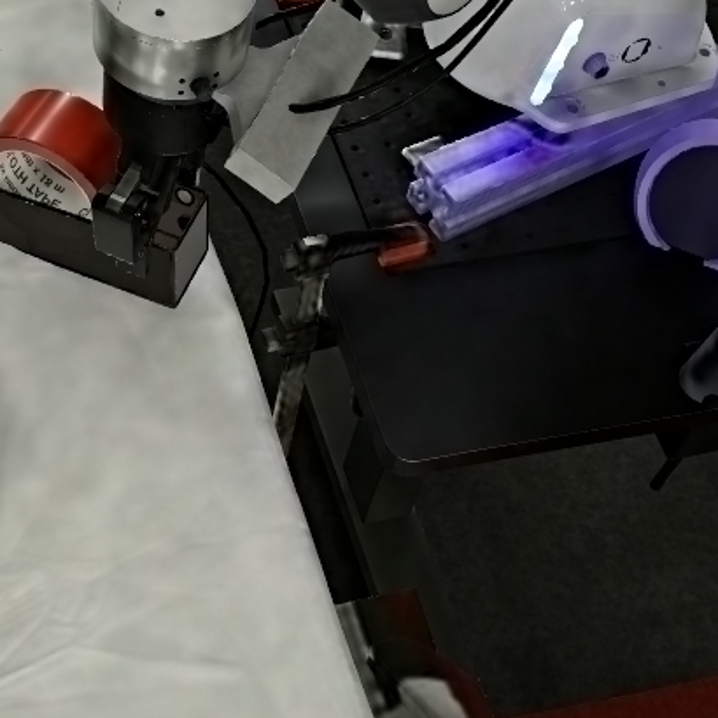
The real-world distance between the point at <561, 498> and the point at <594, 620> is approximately 16.6 centimeters.
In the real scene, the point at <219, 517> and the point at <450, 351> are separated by 19.8 centimeters, point to point.
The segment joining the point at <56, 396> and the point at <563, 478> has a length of 101.3 centimeters.
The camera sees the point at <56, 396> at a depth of 93.3 centimeters.
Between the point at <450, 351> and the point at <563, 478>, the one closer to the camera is the point at <450, 351>.
